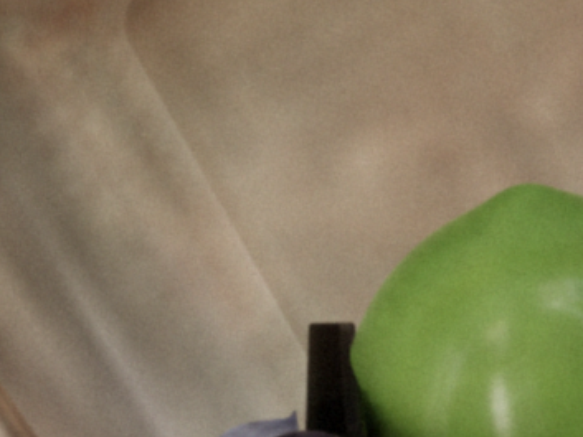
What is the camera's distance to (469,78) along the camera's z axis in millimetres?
350

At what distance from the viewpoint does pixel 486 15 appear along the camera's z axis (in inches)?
13.52

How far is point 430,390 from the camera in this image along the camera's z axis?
13.0cm

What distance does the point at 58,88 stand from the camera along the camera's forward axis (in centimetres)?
34.3

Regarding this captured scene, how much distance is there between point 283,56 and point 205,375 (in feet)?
0.36

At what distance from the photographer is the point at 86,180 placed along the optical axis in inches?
13.68

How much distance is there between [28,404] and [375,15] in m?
0.16

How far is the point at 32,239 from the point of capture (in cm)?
31.9

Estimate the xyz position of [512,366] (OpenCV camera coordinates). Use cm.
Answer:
(2.6, 1.7, 12.5)

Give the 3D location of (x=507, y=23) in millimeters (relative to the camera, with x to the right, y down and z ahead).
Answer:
(68, -61, 344)

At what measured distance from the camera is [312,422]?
13.3 cm

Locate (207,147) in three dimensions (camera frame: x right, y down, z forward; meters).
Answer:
(-0.028, -0.023, 0.357)

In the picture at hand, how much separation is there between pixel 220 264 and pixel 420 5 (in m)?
0.11

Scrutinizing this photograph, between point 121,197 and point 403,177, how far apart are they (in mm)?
93

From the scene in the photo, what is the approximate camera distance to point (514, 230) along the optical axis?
0.443 feet

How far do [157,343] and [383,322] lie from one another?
0.23m

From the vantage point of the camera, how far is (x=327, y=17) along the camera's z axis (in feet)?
1.13

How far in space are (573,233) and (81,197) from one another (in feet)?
0.77
